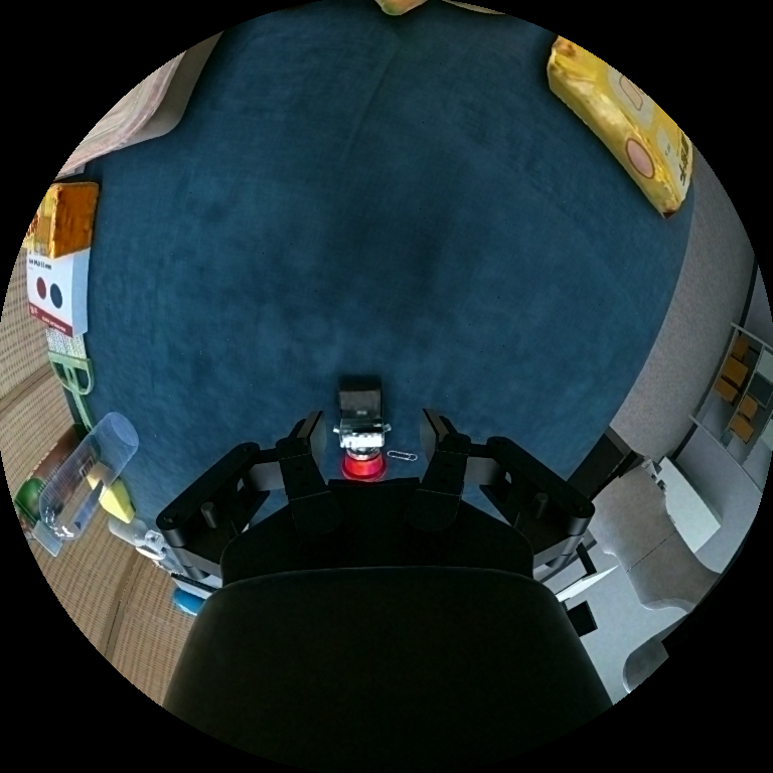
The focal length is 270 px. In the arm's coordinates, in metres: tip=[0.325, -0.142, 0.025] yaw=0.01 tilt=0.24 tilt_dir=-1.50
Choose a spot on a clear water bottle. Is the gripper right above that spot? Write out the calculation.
Clear water bottle: pixel (120, 445)
Spot straight below the gripper: (371, 391)
Offset right in the picture ≈ -0.267 m
Offset up in the picture ≈ -0.047 m
Picture right, in the arm's axes = (cos(yaw), sin(yaw)) = (cos(0.01), sin(0.01)) = (1.000, 0.010)
Picture up, in the arm's axes = (-sin(yaw), cos(yaw)) = (-0.010, 1.000)
Move = offset right × picture right + offset up × picture up = -0.267 × (1.000, 0.010) + (-0.047) × (-0.010, 1.000) = (-0.267, -0.050) m
Target = tip + move = (0.325, -0.142) + (-0.267, -0.050) = (0.058, -0.192) m
Length of the move = √((-0.267)² + (-0.050)²) = 0.272 m
Lined up (within 0.02 m)? 0.272 ≥ 0.02, so no
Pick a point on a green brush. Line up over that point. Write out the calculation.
Green brush: pixel (86, 364)
Spot straight below the gripper: (371, 391)
Offset right in the picture ≈ -0.306 m
Offset up in the picture ≈ 0.036 m
Picture right, in the arm's axes = (cos(yaw), sin(yaw)) = (cos(0.01), sin(0.01)) = (1.000, 0.010)
Picture up, in the arm's axes = (-sin(yaw), cos(yaw)) = (-0.010, 1.000)
Move = offset right × picture right + offset up × picture up = -0.306 × (1.000, 0.010) + 0.036 × (-0.010, 1.000) = (-0.306, 0.033) m
Target = tip + move = (0.325, -0.142) + (-0.306, 0.033) = (0.019, -0.109) m
Length of the move = √((-0.306)² + 0.033²) = 0.308 m
Lined up to begin with (within 0.02 m)? 0.308 ≥ 0.02, so no
